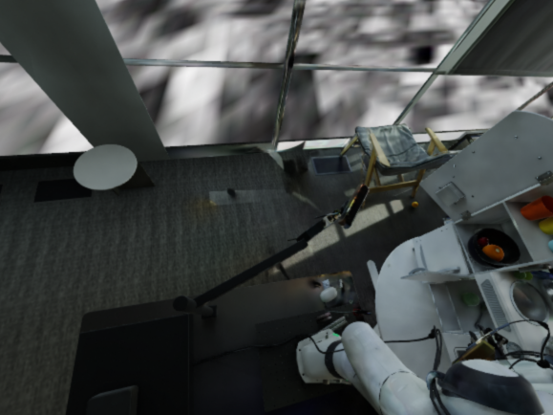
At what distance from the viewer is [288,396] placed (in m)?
0.87

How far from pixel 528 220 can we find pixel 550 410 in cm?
80.3

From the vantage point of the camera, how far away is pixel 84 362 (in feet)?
2.58

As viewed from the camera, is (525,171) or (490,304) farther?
(490,304)

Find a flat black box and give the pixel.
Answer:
(116, 411)

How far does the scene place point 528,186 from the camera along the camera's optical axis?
78.4 cm

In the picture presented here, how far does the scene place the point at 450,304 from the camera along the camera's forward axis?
1.19m

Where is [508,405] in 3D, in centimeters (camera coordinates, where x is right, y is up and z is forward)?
(31.3, -26.7, 28.7)

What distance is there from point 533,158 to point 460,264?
51.4 centimetres

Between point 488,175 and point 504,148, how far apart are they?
4.69 inches

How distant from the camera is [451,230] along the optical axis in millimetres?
1080

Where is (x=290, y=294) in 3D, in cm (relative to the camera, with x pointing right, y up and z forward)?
(7.3, -40.6, 104.4)

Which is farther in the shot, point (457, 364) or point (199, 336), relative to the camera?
point (199, 336)

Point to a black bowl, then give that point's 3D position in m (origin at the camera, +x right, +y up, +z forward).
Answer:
(473, 253), at (0.880, -0.208, 0.963)

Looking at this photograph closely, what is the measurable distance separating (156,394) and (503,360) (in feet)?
3.42

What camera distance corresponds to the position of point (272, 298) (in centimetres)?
102.7

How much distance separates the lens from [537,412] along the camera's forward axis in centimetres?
28.1

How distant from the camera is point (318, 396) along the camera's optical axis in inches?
35.00

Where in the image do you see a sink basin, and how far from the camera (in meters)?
[526,308], 0.890 meters

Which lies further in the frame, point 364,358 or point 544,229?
point 544,229

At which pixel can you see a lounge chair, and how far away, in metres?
(400, 156), 2.185 metres
